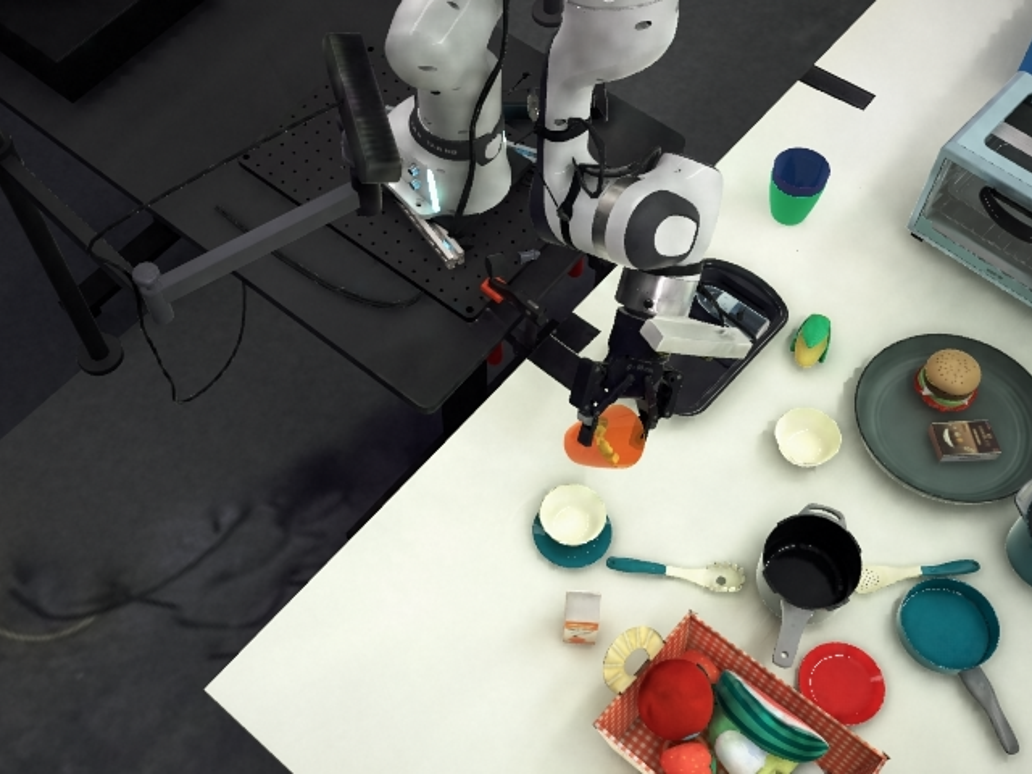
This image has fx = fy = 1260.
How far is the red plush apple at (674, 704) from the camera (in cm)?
133.6
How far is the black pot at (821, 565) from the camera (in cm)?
148.3
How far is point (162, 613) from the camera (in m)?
2.390
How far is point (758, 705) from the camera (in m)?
1.368
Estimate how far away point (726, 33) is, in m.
3.100
